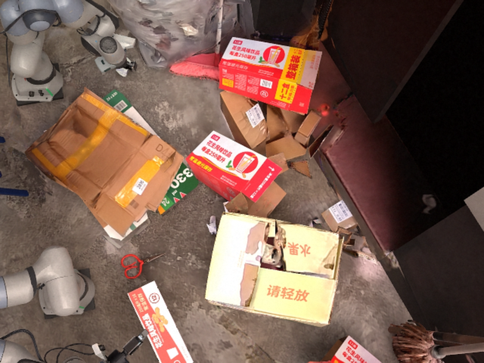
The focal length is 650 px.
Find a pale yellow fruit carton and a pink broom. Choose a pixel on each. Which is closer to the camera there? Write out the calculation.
Pale yellow fruit carton: pixel (290, 302), depth: about 239.5 cm
Pink broom: pixel (209, 65), depth: about 295.4 cm
Comparison: 239.5 < 295.4
Closer to the camera: pale yellow fruit carton
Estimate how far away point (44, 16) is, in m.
2.27
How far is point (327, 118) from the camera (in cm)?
277.8
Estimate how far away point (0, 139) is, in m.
2.82
